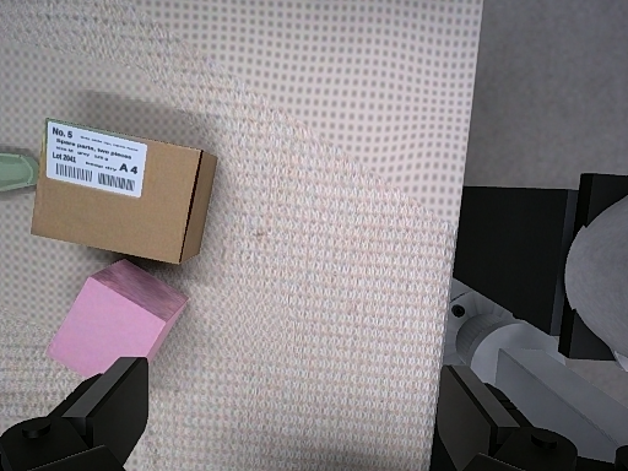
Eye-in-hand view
How far off is the surface at (467, 113) from whoever took this picture? 431 mm.
The pink block @ (90, 341) — depth? 369 mm.
What's the camera depth reading for the brown cardboard box @ (131, 187)? 367 mm.
How far does the pink block @ (90, 341) sit from the surface at (411, 22)? 374 mm.
Depth estimate for the surface at (437, 108), please. 429 mm.
In this picture, how far from the camera is the surface at (352, 337)? 450 mm.
